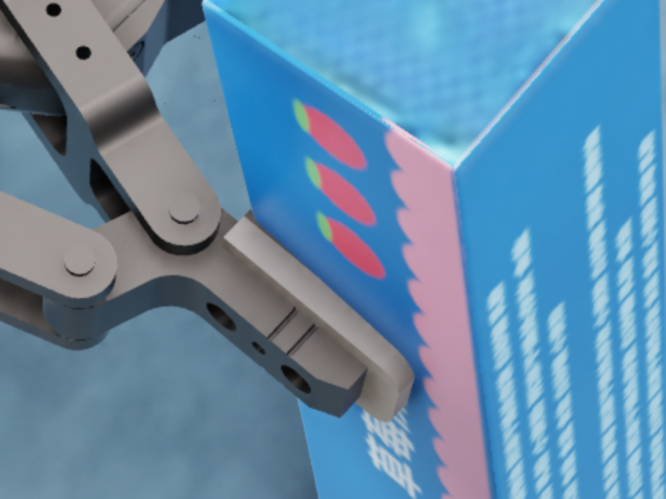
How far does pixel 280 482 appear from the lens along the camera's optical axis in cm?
68.8

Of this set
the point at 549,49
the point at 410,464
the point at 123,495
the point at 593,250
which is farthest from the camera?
the point at 123,495

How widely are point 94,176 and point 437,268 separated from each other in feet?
0.274

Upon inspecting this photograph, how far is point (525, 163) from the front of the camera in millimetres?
489

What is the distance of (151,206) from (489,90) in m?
0.087

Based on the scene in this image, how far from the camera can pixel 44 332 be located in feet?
1.828

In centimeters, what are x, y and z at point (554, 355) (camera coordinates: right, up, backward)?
(3.5, -1.7, -54.1)

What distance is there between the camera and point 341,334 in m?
0.541

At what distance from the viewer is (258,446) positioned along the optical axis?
69.3 cm

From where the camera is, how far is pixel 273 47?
1.595 ft

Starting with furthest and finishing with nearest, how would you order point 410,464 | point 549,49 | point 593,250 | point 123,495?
point 123,495 → point 410,464 → point 593,250 → point 549,49

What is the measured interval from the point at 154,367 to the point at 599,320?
0.577 feet

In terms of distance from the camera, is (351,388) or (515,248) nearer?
(515,248)

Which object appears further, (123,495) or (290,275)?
(123,495)

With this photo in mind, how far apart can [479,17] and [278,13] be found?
0.029m

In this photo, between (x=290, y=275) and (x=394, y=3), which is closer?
(x=394, y=3)

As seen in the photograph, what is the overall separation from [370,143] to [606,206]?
0.055 m

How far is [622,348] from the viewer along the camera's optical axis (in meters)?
0.566

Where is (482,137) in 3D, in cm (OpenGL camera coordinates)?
(2.1, 1.6, -47.2)

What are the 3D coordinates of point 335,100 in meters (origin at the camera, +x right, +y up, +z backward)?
(0.000, 0.021, -0.482)

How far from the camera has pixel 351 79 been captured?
48.1cm

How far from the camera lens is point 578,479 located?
0.583 meters

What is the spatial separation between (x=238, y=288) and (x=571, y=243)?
5.8cm
